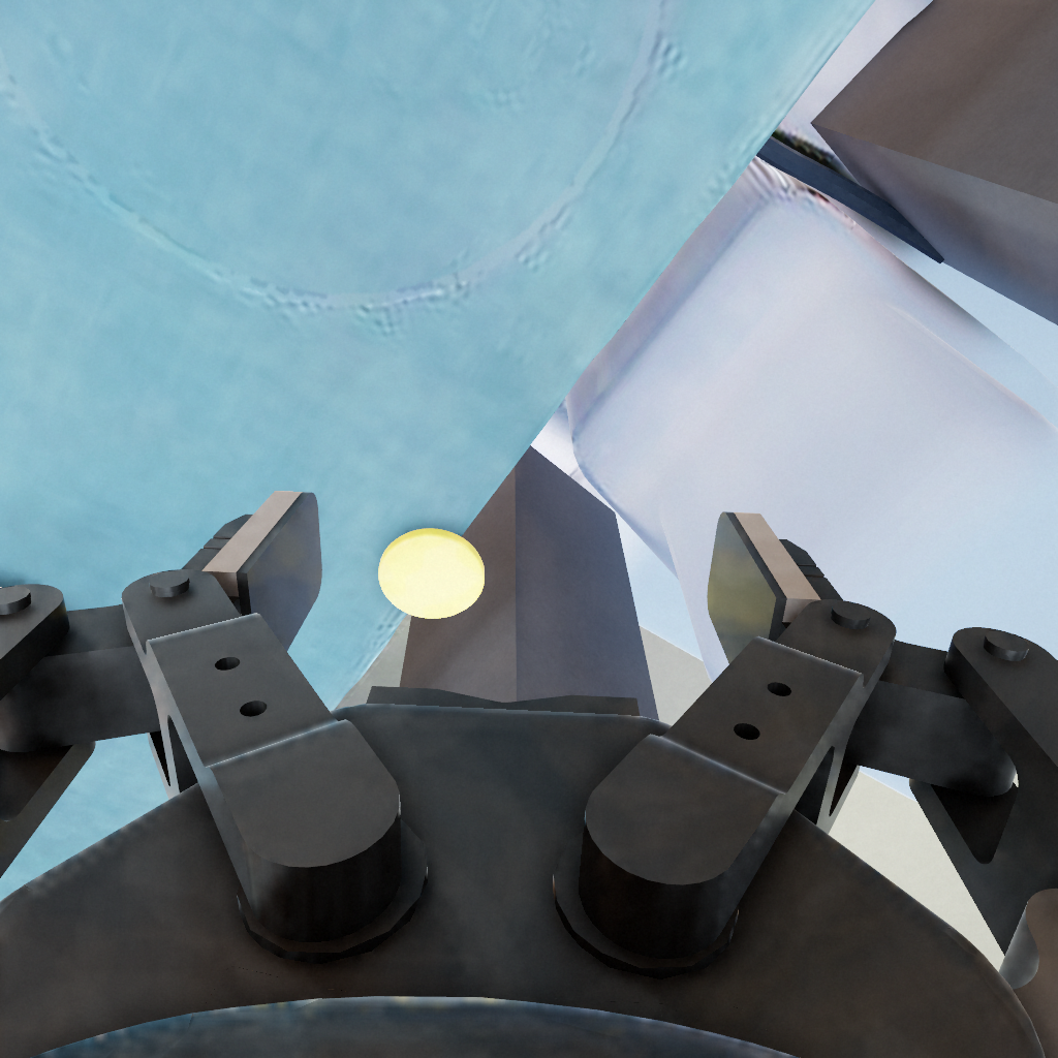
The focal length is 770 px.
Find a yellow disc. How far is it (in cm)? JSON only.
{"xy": [450, 573], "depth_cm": 35.5}
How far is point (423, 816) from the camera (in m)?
0.070
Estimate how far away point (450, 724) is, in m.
0.082
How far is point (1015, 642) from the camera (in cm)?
9.9
